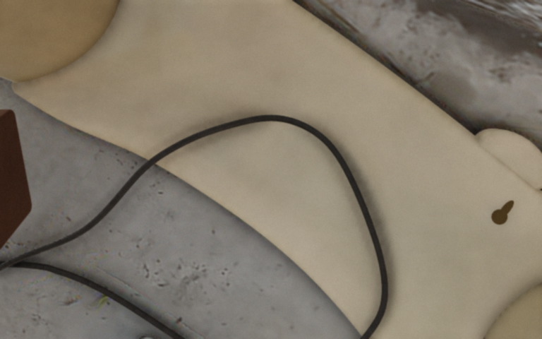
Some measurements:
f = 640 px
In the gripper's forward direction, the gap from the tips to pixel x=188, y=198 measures 34.3 centimeters.
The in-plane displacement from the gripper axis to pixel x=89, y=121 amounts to 14.4 centimeters to the left and 12.2 centimeters down.
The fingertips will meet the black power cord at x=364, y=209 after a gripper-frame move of 4.9 centimeters to the right, 16.3 centimeters down and 29.9 centimeters forward.
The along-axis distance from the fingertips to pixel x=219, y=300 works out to 31.6 centimeters.
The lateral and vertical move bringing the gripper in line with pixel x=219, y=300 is 5.1 centimeters to the left and 25.0 centimeters down.
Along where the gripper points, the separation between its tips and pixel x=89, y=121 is 34.9 centimeters.
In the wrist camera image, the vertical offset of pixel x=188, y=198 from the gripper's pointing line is 17.9 centimeters down.
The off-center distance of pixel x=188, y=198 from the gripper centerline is 7.5 centimeters to the left.
